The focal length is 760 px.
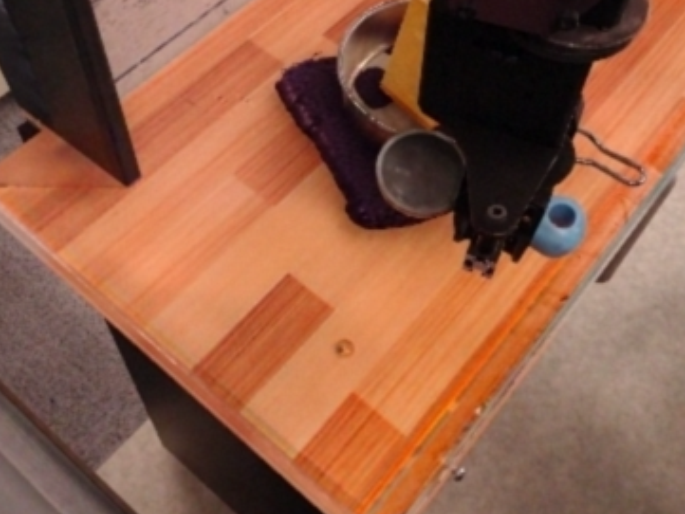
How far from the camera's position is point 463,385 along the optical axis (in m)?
0.34

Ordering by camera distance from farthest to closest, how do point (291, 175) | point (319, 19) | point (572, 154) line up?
point (319, 19) → point (291, 175) → point (572, 154)

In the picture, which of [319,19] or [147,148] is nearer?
[147,148]

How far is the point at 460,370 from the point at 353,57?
176 millimetres

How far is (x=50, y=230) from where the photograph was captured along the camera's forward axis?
1.229 feet

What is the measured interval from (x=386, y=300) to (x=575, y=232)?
10.6 centimetres

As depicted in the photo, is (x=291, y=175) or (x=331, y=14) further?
(x=331, y=14)

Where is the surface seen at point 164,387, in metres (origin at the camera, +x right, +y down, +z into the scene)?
(-0.150, 0.110, 0.640)

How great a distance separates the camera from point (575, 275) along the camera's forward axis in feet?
1.21

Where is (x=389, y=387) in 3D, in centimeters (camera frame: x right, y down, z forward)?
(2.1, 5.8, 33.8)

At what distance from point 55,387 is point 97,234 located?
61.5 centimetres

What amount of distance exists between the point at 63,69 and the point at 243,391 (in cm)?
16.4

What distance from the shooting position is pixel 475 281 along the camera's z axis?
1.199 feet

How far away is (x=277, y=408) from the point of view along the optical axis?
33.2 cm

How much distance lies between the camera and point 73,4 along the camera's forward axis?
11.50 inches

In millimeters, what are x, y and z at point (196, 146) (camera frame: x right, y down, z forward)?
(-77, -58, 402)

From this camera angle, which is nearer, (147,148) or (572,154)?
(572,154)

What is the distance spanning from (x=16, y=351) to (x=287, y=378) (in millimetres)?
716

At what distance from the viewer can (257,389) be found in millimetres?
336

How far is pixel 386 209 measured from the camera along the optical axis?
14.57 inches

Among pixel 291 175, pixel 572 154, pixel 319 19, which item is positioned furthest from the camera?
pixel 319 19

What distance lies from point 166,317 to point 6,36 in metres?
0.15

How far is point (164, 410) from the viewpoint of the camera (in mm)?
716
